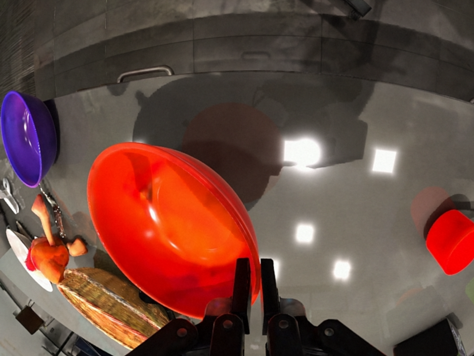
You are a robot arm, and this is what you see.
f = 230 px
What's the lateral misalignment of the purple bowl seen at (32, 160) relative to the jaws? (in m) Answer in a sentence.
Lining my fingers up with the purple bowl seen at (32, 160) takes a sideways move of 0.350 m left.
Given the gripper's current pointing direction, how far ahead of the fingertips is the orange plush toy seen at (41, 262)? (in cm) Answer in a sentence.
In the pointing direction, the distance still to close between the jaws and the orange plush toy seen at (41, 262) is 9.1 cm.
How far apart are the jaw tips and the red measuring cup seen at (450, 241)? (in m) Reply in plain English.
Straight-line range from the fingertips to the red measuring cup seen at (450, 241): 0.176 m.
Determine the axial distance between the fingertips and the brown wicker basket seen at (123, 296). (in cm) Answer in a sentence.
Projected onto the approach axis, the distance from the fingertips to the brown wicker basket seen at (123, 296) comes to 9.0 cm.
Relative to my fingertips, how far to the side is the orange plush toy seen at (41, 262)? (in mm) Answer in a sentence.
The side-to-side move that centers the gripper on the orange plush toy seen at (41, 262) is 362 mm left.
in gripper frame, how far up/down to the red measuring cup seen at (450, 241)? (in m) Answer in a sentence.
The up/down offset of the red measuring cup seen at (450, 241) from the tool axis, in the gripper frame, is 0.014 m down.
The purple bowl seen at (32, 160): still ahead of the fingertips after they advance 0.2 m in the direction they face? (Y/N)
N.
